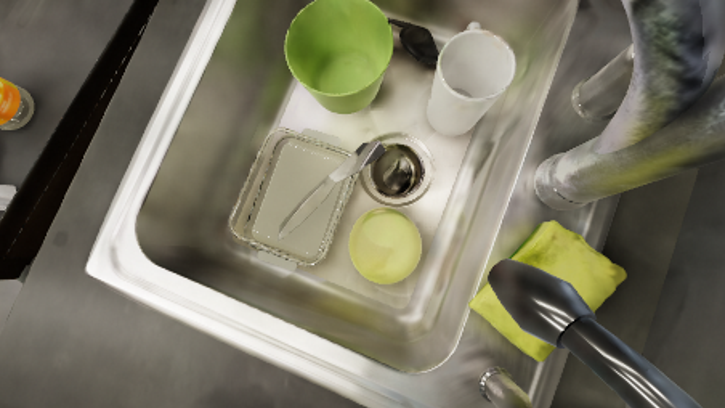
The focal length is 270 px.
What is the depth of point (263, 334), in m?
0.270
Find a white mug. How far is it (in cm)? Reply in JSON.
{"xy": [481, 81], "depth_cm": 37.5}
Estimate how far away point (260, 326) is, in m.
0.271
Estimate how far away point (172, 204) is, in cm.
33.0
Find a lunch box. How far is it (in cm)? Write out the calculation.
Position in the image: (292, 171)
Endpoints: (271, 251), (319, 139)
Size in pixels = √((319 - 271)² + (251 - 139)²) = 122 px
Real size ≈ 17.7 cm
Distance = focal length × real size / size in pixels = 270 × 17.7 / 122 = 39.2 cm
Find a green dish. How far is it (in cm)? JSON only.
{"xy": [336, 66], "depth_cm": 42.8}
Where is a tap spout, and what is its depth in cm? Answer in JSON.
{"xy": [687, 60], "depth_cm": 12.3}
